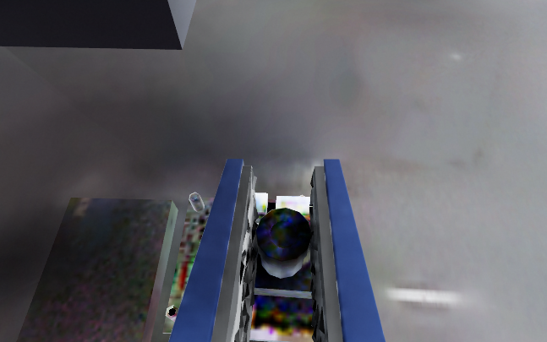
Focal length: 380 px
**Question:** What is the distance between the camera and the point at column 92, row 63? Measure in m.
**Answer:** About 0.17 meters.

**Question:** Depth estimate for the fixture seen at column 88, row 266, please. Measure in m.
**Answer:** Depth: 0.11 meters.

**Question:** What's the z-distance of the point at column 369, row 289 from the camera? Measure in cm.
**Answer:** 6 centimeters.

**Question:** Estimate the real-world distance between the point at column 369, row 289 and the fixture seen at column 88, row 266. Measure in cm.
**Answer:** Close to 9 centimeters.

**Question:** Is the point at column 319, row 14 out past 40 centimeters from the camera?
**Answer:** No.

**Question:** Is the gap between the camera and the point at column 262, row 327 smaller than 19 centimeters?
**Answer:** Yes.

